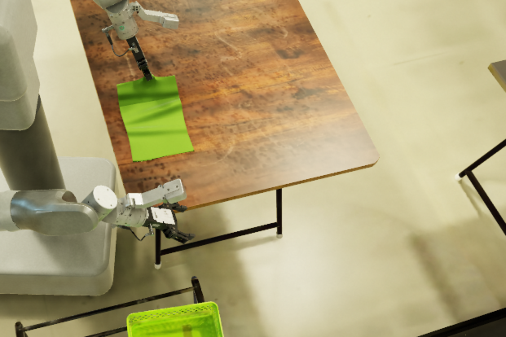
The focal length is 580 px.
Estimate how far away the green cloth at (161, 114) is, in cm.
164.3
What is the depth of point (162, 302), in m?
2.185
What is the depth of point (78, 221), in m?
1.189
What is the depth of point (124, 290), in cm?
219.9
